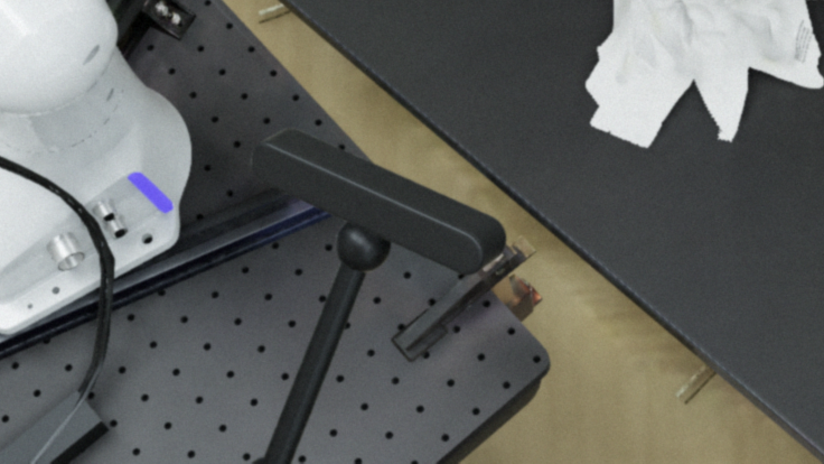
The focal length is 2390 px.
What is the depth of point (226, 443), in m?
1.79
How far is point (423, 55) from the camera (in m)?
1.94
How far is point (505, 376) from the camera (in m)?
1.79
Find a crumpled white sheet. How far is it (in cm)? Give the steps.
Pixel: (679, 14)
Edge pixels: (598, 51), (815, 37)
Size in pixels = sqrt((815 - 598)^2 + (51 - 37)^2) = 217 px
Physical size: about 17.4 cm
Distance from the camera = focal length * physical size / size in pixels = 2390 * 17.4 / 217 = 191.6 cm
